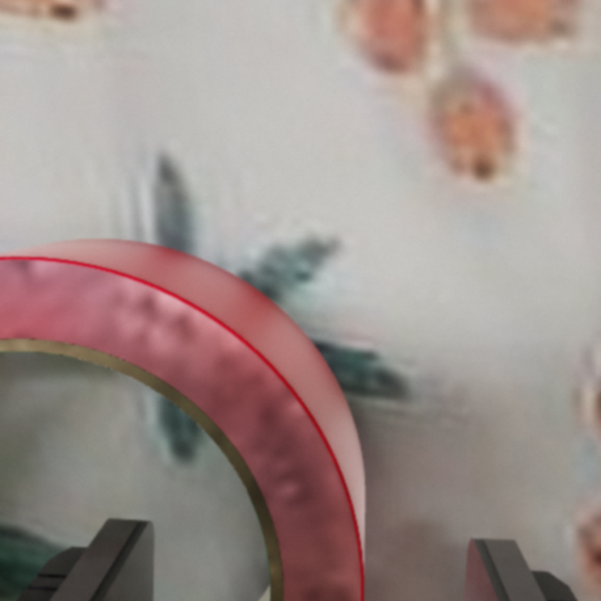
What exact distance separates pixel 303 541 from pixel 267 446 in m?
0.02

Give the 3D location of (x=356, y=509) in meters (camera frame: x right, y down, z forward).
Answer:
(0.009, 0.032, 0.143)

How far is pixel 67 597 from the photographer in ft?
0.39

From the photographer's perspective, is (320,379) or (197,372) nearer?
(197,372)

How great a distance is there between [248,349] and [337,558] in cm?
3.5

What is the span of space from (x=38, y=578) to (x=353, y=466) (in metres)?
0.05

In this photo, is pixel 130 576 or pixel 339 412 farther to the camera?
pixel 339 412

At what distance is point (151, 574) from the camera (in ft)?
0.50

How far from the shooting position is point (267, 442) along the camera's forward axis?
0.14 meters

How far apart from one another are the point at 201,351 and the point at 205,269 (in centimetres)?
3.6

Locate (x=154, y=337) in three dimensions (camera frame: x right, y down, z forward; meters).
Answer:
(-0.021, 0.006, 0.137)

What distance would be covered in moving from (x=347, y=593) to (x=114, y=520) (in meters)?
0.04

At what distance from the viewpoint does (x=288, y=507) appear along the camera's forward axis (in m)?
0.14

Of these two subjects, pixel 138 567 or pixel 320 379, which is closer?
pixel 138 567

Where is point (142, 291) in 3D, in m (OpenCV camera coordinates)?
(-0.023, -0.001, 0.136)

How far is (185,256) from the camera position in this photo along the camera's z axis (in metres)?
0.18

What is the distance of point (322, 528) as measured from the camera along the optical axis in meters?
0.14

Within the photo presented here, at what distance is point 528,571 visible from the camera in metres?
0.13

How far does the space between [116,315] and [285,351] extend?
0.03 metres

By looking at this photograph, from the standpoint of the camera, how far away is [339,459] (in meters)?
0.14

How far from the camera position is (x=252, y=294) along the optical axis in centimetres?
17.3
